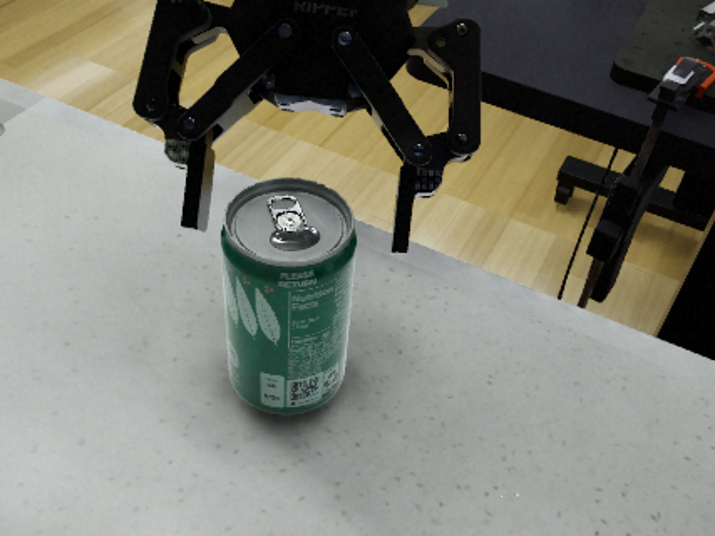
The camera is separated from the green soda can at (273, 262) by 314 mm.
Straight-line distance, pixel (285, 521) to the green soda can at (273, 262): 117 mm.
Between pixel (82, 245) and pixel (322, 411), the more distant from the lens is pixel (82, 245).
